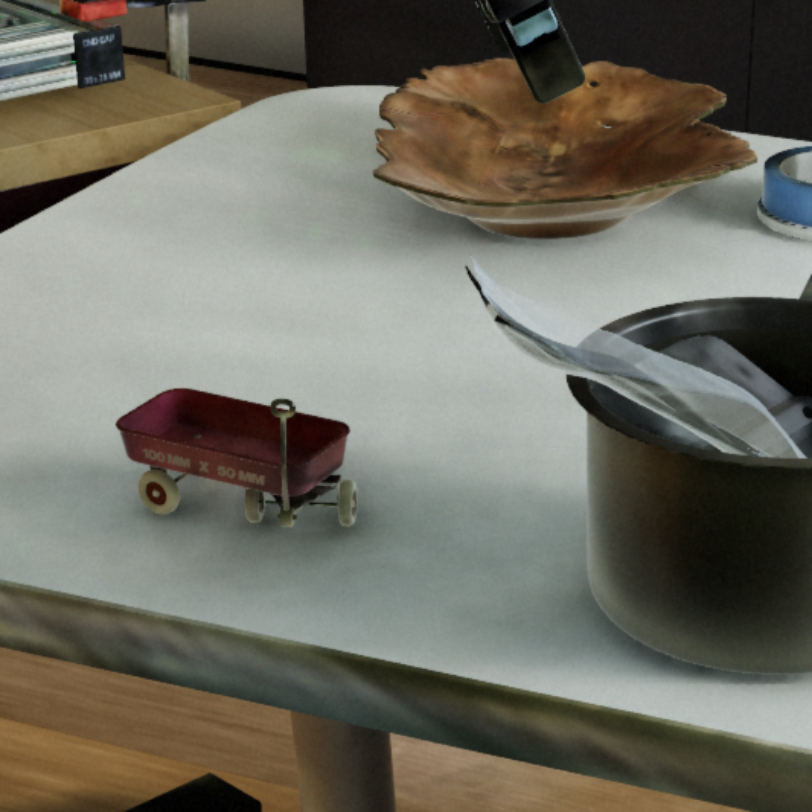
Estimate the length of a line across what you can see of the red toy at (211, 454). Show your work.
Physical size ≈ 9.9 cm
Opposite edges: (123, 445), (339, 468)
Size in the image = sqrt((339 - 123)^2 + (468 - 445)^2) = 217 px
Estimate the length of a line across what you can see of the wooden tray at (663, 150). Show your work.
Physical size ≈ 24.0 cm
Opposite edges: (376, 144), (757, 155)
Size in the image = sqrt((757 - 376)^2 + (155 - 144)^2) = 381 px
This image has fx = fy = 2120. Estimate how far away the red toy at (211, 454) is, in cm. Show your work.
Depth = focal length * physical size / size in the image = 2120 * 9.9 / 217 = 96.7 cm
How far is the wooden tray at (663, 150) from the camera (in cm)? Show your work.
Depth = focal length * physical size / size in the image = 2120 * 24.0 / 381 = 133.5 cm
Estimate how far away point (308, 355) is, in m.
1.142
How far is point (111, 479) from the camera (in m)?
1.006
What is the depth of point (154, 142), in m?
1.496
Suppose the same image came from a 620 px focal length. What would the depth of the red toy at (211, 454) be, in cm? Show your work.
Depth = focal length * physical size / size in the image = 620 * 9.9 / 217 = 28.3 cm
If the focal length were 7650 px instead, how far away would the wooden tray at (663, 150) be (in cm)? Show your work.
Depth = focal length * physical size / size in the image = 7650 * 24.0 / 381 = 481.9 cm
